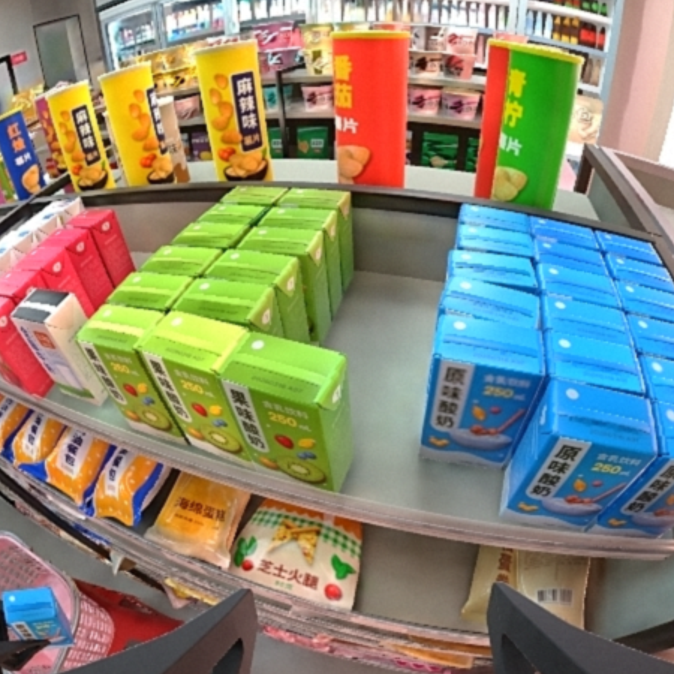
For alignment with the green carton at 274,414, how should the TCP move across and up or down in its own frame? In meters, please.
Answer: left by 0.052 m / up by 0.016 m
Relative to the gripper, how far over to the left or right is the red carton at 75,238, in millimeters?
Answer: left by 315 mm
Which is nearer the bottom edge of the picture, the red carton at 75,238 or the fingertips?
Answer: the fingertips
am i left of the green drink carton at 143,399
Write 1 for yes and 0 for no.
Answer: 0
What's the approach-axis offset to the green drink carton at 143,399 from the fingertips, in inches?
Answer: 6.7 in
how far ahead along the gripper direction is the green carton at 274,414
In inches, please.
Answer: 4.8 in
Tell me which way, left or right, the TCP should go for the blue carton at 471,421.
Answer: right
